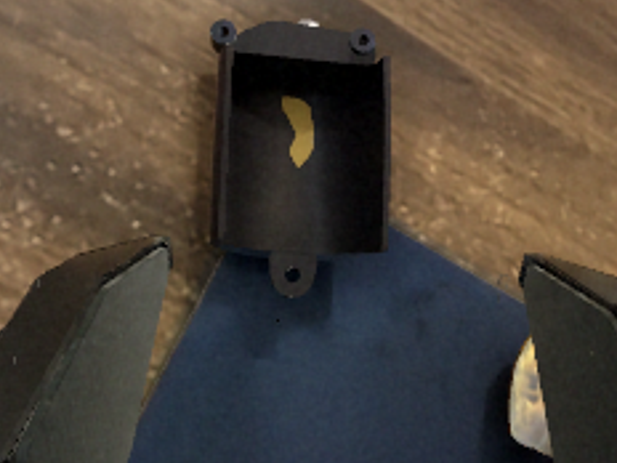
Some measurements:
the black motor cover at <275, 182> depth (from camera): 16 cm.
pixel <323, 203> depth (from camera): 15 cm.
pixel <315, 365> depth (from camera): 16 cm.
